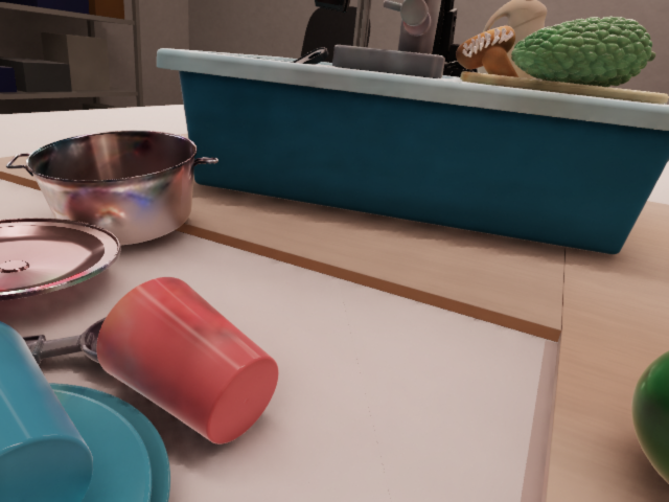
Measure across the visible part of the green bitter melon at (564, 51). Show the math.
Real size: about 9.2 cm
Endpoints: (512, 51), (653, 51)
Apparent size = 653 - 512 = 141 px
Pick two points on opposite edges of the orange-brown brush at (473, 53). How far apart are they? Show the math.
Real size: about 3.6 cm
Endpoints: (455, 55), (508, 51)
Apparent size = sqrt((508 - 455)^2 + (55 - 51)^2) = 53 px
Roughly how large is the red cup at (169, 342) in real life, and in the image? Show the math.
Real size: about 6.4 cm
Endpoints: (114, 305), (266, 407)
Apparent size = sqrt((266 - 114)^2 + (407 - 305)^2) = 183 px
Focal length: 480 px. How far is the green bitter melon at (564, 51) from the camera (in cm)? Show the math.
Distance from the camera = focal length * real size / apparent size = 480 * 9.2 / 141 = 31.3 cm
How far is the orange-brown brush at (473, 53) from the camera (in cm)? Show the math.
Distance from the camera = focal length * real size / apparent size = 480 * 3.6 / 53 = 32.6 cm
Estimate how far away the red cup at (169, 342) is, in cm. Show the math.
Distance from the camera = focal length * real size / apparent size = 480 * 6.4 / 183 = 16.8 cm
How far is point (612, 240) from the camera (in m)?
0.36
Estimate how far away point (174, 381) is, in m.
0.15
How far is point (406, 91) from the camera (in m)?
0.34
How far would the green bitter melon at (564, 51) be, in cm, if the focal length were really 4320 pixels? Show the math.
Distance from the camera = focal length * real size / apparent size = 4320 * 9.2 / 141 = 281.9 cm
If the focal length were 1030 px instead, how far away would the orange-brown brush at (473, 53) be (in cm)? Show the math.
Distance from the camera = focal length * real size / apparent size = 1030 * 3.6 / 53 = 70.0 cm
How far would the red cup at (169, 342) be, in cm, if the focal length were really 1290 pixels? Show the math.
Distance from the camera = focal length * real size / apparent size = 1290 * 6.4 / 183 = 45.1 cm
